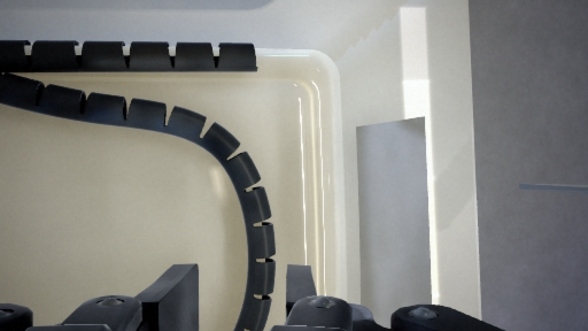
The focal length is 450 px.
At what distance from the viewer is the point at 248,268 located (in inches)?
6.71

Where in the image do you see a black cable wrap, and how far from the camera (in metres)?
[193, 122], 0.160 metres

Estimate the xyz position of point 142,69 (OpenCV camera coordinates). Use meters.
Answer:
(-0.054, -0.034, 0.159)

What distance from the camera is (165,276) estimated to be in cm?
11.8

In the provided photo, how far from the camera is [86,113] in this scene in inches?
5.98

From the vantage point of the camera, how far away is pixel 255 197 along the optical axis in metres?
0.166

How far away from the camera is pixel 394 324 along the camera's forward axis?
0.261 feet

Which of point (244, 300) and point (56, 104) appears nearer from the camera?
point (56, 104)

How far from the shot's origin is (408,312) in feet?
0.270

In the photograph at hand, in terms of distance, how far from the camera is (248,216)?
16.7 centimetres

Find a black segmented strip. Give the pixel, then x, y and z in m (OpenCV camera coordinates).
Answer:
[157, 53], at (-0.048, -0.039, 0.157)

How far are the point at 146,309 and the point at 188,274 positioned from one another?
26 mm

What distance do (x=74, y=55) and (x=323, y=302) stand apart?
0.396ft

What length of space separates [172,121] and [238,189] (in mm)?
34

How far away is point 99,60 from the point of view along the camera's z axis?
0.503 ft

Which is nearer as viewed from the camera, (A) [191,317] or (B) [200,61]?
(A) [191,317]

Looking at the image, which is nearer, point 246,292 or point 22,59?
point 22,59

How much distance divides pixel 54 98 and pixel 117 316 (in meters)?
0.097

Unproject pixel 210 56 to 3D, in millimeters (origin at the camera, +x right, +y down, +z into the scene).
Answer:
(-30, -39, 161)
